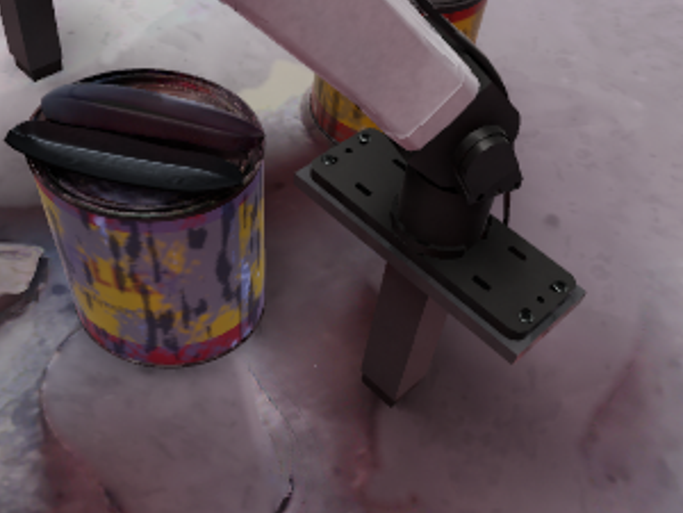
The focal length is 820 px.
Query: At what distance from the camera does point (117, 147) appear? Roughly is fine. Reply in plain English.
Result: It's 61 cm away.
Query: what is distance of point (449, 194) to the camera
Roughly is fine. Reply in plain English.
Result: 52 cm or so.
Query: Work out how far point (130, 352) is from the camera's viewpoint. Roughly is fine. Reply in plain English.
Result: Depth: 71 cm.
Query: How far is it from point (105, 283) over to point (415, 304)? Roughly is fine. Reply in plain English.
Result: Somewhere around 24 cm.
